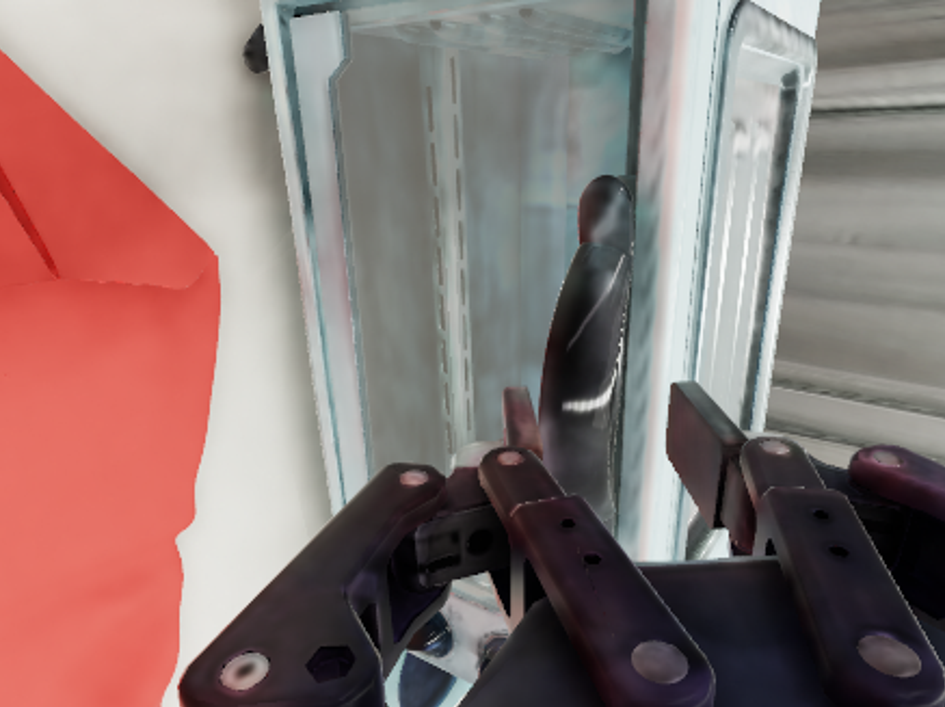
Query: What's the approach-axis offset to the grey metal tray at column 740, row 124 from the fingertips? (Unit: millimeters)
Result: About 117 mm.
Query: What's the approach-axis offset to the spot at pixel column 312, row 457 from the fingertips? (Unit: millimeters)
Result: About 171 mm.
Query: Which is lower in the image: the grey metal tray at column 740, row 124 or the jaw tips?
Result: The jaw tips.
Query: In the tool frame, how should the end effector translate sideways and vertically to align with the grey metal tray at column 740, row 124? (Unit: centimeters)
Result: 7.5 cm right; 7.2 cm up.
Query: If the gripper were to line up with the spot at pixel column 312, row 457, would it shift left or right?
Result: Left.
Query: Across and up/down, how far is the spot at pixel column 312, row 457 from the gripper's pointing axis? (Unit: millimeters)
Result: 124 mm left; 103 mm down.
